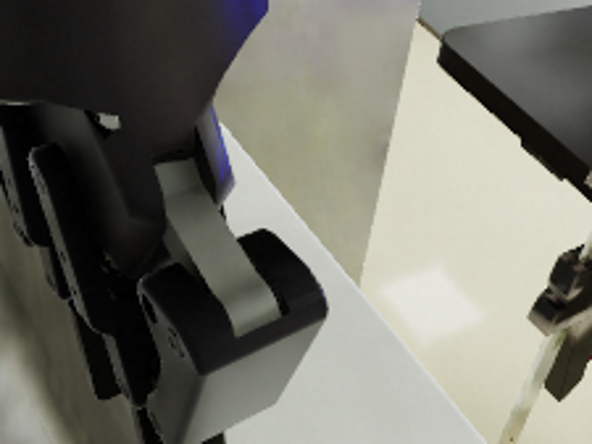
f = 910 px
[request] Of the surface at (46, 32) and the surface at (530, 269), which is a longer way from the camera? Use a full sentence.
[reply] When the surface at (46, 32) and the surface at (530, 269) are compared by camera distance, the farther is the surface at (530, 269).
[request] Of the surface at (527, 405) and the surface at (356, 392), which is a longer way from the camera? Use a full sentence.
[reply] When the surface at (527, 405) and the surface at (356, 392) are compared by camera distance, the farther is the surface at (527, 405).
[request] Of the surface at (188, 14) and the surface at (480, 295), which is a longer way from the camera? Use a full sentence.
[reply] When the surface at (188, 14) and the surface at (480, 295) are compared by camera distance, the farther is the surface at (480, 295).
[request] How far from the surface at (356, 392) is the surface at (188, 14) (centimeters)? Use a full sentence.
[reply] The vector from the surface at (188, 14) to the surface at (356, 392) has a length of 22.9 cm.
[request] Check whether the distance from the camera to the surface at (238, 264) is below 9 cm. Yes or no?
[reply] no
